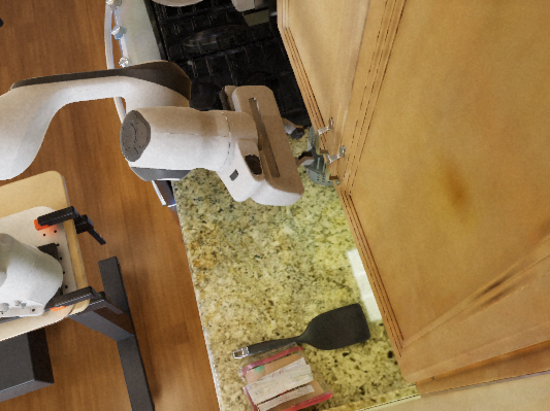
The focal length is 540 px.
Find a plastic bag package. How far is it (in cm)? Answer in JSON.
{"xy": [279, 383], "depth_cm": 123.4}
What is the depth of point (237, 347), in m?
1.344
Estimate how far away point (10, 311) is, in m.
1.354
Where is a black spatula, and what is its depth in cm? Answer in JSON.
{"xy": [336, 330], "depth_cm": 133.7}
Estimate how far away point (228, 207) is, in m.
1.487
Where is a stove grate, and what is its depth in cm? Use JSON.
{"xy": [226, 56], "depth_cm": 162.2}
